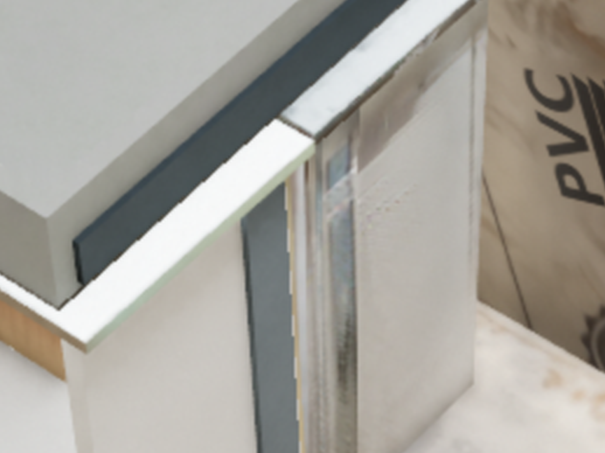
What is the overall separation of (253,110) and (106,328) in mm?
194

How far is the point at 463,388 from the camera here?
2869 millimetres

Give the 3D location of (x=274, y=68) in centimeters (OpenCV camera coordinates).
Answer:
(-1.9, -11.0, 237.0)

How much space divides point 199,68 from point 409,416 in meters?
0.580

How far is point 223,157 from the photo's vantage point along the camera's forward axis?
2.367 m

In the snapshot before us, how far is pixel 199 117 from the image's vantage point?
2.327m

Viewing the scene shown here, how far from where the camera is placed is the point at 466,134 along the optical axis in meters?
2.639

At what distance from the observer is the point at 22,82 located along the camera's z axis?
243.8cm

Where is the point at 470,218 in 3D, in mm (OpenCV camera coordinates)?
(135, -7, 2719)

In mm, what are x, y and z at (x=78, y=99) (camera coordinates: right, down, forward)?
(-159, -91, 2426)

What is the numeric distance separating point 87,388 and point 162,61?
0.254 meters

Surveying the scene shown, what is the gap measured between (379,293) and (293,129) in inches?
10.91

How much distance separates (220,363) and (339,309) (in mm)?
140

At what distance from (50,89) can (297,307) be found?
0.273 meters

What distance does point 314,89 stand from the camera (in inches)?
95.95

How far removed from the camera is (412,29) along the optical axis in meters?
2.477

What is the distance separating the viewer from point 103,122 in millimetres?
2409

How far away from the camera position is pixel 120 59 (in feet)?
8.042
